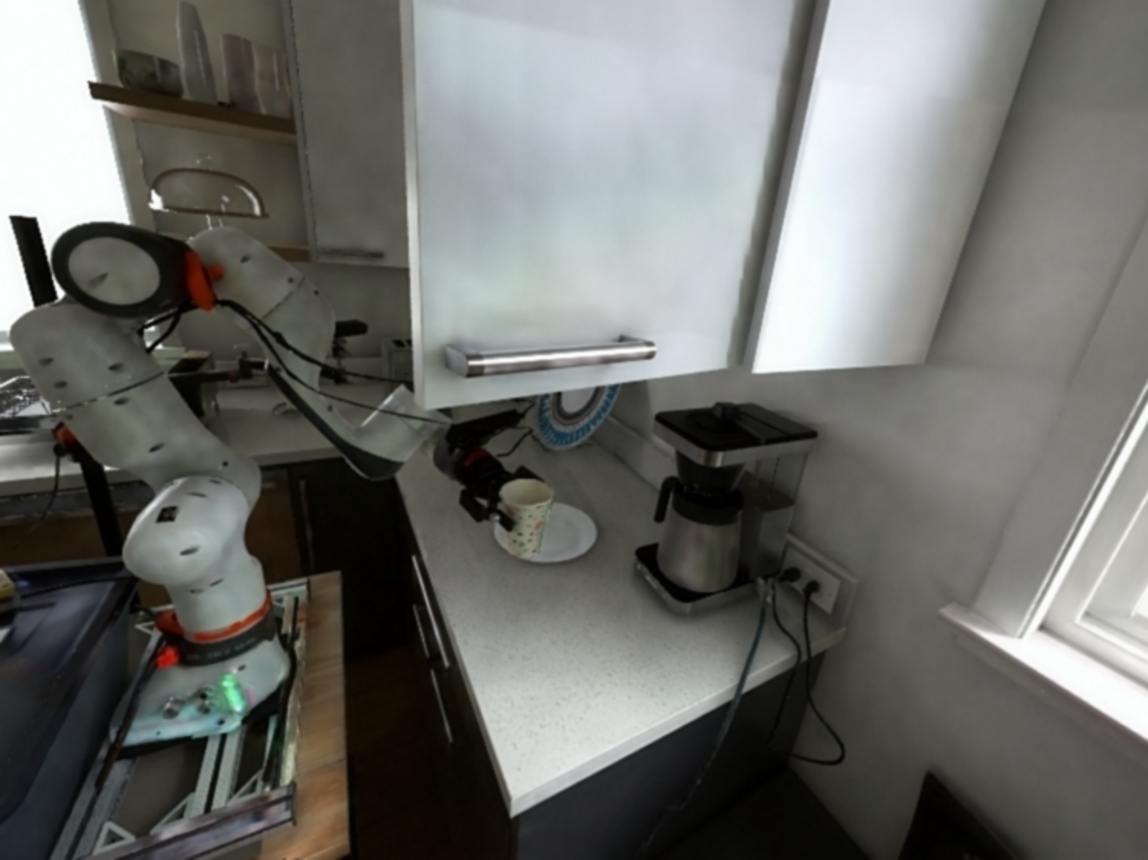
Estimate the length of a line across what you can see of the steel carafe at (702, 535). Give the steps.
Actual size ≈ 13.8 cm
Edges: (663, 531), (739, 539)
Size in pixels = √((739 − 663)² + (539 − 531)²) = 76 px
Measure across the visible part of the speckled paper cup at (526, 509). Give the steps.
Actual size ≈ 13.3 cm
Edges: (526, 479), (526, 558)
Size in pixels = 558 − 479 = 79 px
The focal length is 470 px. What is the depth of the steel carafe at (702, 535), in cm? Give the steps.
Depth = focal length × actual size / size in pixels = 470 × 13.8 / 76 = 85.3 cm
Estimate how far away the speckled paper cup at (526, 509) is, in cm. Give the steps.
Depth = focal length × actual size / size in pixels = 470 × 13.3 / 79 = 79.1 cm
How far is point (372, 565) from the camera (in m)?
1.578
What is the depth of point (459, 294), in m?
0.311
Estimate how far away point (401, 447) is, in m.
0.790
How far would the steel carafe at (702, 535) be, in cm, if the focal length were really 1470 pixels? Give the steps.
Depth = focal length × actual size / size in pixels = 1470 × 13.8 / 76 = 266.9 cm
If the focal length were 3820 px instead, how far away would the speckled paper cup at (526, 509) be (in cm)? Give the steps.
Depth = focal length × actual size / size in pixels = 3820 × 13.3 / 79 = 643.1 cm
